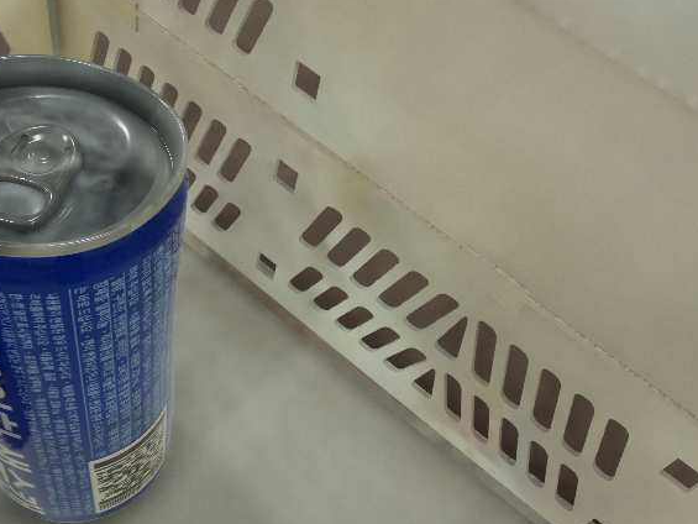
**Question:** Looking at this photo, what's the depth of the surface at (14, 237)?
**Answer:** Approximately 4.7 inches.

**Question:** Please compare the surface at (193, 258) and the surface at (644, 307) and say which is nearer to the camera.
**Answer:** The surface at (644, 307).

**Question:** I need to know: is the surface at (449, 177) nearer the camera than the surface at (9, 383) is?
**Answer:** No.

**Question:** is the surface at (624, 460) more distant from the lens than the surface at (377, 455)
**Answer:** No.

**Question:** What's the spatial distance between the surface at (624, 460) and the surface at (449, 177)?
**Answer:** Approximately 3.8 inches.

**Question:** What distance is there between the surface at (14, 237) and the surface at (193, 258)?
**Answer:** Approximately 6.5 inches.

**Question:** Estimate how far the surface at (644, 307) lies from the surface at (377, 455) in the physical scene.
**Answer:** Approximately 4.6 inches.

